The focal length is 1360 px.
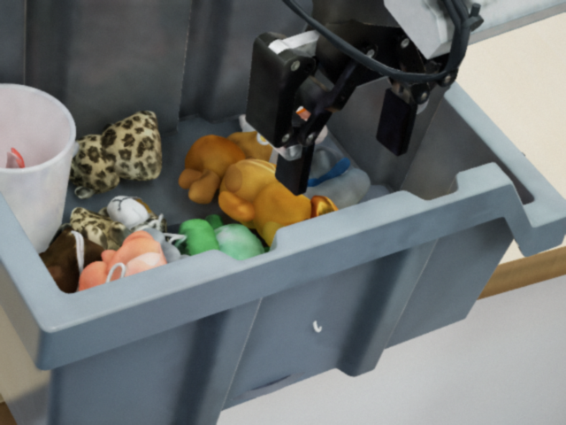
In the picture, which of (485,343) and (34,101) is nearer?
(34,101)

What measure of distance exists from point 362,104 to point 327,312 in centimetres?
21.4

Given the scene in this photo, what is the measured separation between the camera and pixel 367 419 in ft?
3.596

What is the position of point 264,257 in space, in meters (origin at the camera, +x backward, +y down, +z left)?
(-0.685, 0.022, 0.009)

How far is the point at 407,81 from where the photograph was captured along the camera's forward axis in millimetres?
643

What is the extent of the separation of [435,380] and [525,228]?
31.9 centimetres

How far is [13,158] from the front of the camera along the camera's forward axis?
794 mm

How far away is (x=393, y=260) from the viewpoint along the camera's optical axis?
776 mm

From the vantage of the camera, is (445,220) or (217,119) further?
(217,119)

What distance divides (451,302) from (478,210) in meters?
0.132

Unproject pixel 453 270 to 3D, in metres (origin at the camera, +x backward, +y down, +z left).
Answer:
(-0.845, 0.036, -0.106)

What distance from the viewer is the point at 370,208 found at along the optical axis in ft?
2.376

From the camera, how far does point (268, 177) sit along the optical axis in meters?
0.883

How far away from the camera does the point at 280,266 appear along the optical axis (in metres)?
0.695

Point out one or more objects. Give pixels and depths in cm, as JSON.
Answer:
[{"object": "plush leopard", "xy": [109, 159], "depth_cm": 90.1}]

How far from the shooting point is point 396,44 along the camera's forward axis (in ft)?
2.453

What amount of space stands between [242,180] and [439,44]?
0.277 metres

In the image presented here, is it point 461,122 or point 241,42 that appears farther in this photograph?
point 241,42
